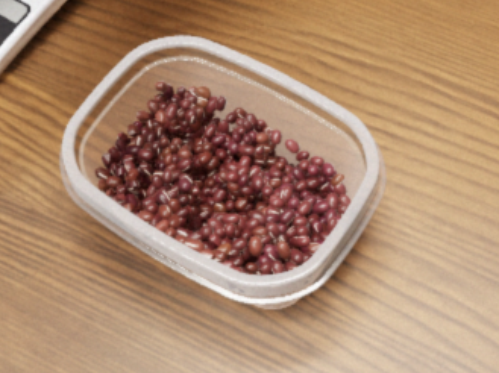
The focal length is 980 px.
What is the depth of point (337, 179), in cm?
52.5
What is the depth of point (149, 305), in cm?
53.7
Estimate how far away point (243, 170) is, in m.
0.53
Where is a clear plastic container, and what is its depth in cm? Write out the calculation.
Pixel: (314, 135)
Edge pixels: (94, 90), (353, 245)
Apparent size = √((353 - 94)² + (245 - 90)²) = 302 px
True size ≈ 16.2 cm
Distance from the camera = focal length × true size / apparent size = 980 × 16.2 / 302 = 52.6 cm
